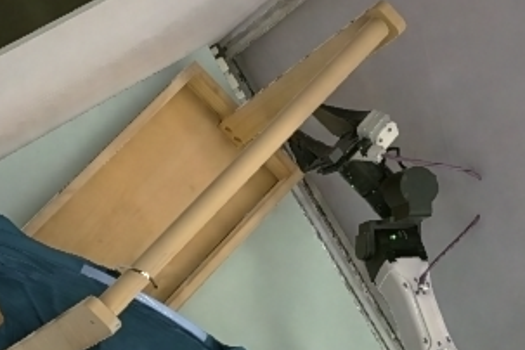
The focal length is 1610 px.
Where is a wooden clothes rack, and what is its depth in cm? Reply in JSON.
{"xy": [132, 207], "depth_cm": 236.8}
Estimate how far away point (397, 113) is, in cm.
223.9
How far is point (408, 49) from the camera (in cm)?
213.7
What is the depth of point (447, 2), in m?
2.012
